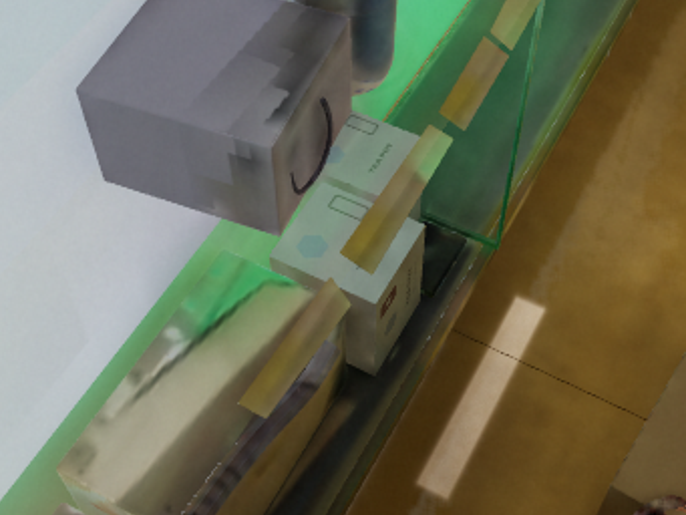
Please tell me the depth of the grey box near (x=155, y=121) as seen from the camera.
62.8cm
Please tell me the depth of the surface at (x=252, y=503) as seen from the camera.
88.8cm
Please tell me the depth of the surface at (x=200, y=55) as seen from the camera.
65.1cm
